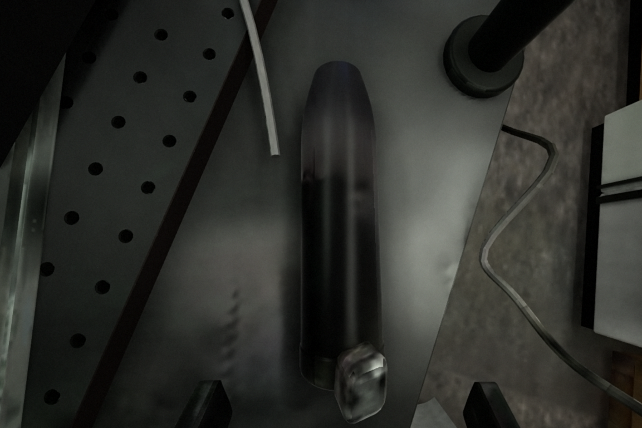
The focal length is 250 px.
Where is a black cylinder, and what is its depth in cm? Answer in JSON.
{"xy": [357, 372], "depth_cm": 8.6}
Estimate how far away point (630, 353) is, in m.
1.001
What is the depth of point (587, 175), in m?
1.082
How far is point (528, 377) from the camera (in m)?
0.966
